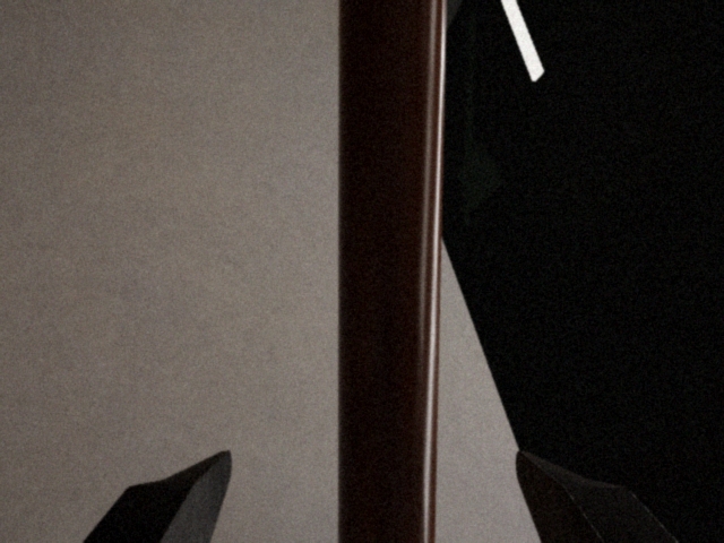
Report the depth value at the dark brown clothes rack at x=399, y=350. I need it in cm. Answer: It's roughly 13.6 cm from the lens.
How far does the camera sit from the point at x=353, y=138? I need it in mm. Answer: Roughly 133 mm from the viewpoint.
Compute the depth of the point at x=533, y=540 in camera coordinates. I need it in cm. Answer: The camera is 123.2 cm from the point at x=533, y=540.
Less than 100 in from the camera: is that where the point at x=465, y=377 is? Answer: yep
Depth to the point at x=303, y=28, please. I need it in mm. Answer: 1829 mm from the camera.
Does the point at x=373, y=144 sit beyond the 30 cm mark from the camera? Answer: nope
